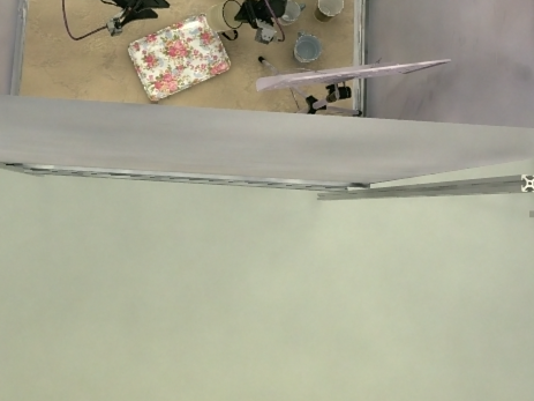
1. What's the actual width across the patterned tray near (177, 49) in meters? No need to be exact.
About 0.2 m
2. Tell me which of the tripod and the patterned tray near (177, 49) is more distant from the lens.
The patterned tray
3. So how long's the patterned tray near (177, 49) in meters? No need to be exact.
About 0.3 m
